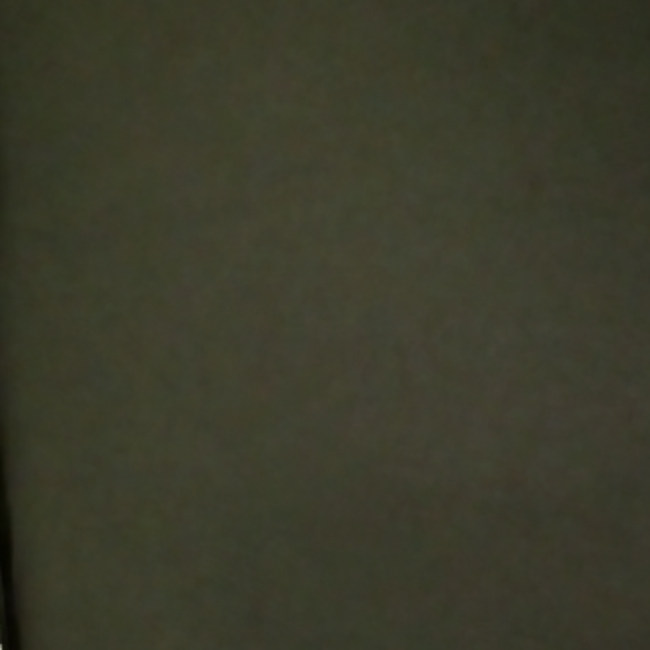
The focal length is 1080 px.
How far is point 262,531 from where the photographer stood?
0.24m

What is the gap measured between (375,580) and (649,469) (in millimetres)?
66

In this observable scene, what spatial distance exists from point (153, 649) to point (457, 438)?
0.279ft

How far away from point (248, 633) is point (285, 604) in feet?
0.04

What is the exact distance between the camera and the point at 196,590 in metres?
0.24

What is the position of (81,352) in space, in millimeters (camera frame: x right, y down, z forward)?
(-55, 6, 244)

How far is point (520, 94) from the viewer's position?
24.8 cm

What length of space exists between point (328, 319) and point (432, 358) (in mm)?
25

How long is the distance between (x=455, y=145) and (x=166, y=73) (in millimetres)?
66

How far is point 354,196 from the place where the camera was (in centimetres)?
24.6

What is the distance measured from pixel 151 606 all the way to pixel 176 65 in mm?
122

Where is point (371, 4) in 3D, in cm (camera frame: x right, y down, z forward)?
(1.0, -7.0, 24.8)

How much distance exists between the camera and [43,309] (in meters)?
0.24

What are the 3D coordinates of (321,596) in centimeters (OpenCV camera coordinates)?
(-0.1, 6.2, 24.3)

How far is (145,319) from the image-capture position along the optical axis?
0.24m

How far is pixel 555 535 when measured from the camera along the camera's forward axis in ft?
0.80

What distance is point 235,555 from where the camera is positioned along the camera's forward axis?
0.798ft

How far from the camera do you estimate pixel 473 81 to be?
0.25 meters
